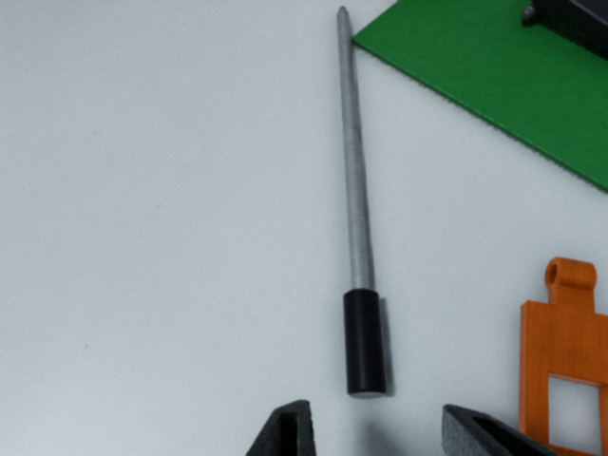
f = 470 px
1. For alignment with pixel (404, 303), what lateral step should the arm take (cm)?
1.8 cm right.
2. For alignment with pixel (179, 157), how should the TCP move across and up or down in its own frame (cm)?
6.7 cm left, then 6.9 cm up.
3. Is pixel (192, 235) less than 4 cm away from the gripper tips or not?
Nope.
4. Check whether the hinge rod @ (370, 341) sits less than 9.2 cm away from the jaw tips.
Yep.
